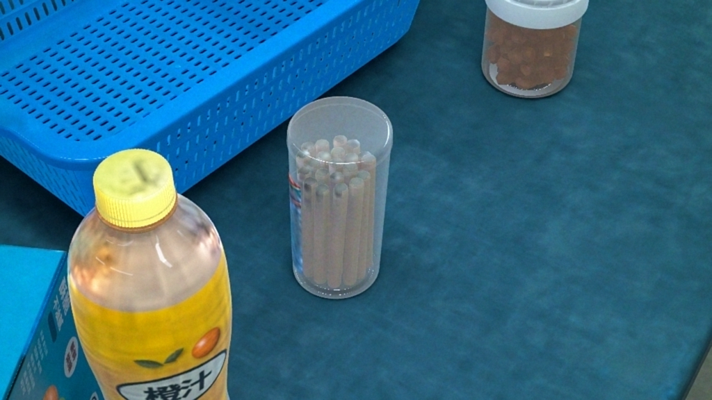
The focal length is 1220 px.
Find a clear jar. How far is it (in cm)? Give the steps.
Position in the image: (336, 251)
Edges: (290, 224), (382, 225)
Apparent span = sqrt((382 - 290)^2 + (225 - 224)^2) = 92 px
Actual span ≈ 5.1 cm
Depth = focal length * actual span / apparent span = 1220 * 5.1 / 92 = 67.6 cm
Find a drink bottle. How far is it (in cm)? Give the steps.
Position in the image: (139, 282)
Edges: (69, 294), (230, 294)
Apparent span = 230 - 69 = 161 px
Actual span ≈ 6.5 cm
Depth = focal length * actual span / apparent span = 1220 * 6.5 / 161 = 49.3 cm
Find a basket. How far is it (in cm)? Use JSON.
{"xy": [48, 150], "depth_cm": 63.9}
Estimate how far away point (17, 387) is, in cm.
49.9
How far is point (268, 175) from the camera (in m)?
0.779
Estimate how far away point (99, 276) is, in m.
0.471
